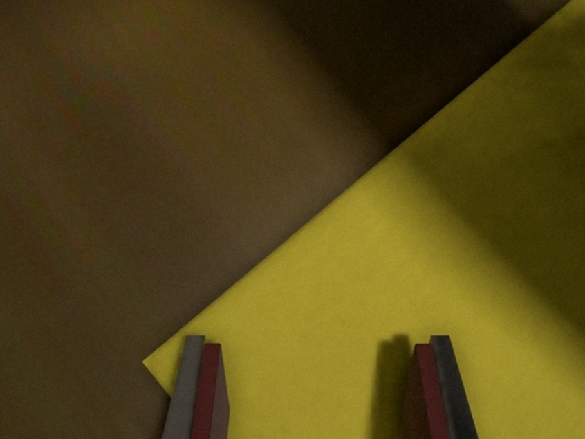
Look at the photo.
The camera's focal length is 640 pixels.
The distance between the lens and pixel x=200, y=93 is 15.9 cm.
The distance between the lens and pixel x=494, y=97 is 15.2 cm.
The distance between the lens and pixel x=491, y=234 is 14.6 cm.
The distance between the lens and pixel x=364, y=229 is 14.7 cm.
The distance between the lens and pixel x=327, y=253 is 14.6 cm.
The distance between the lens and pixel x=438, y=324 is 14.2 cm.
distance from pixel x=327, y=253 to pixel x=200, y=93 is roughly 5.1 cm
The camera sees pixel x=225, y=236 at a depth of 15.2 cm.
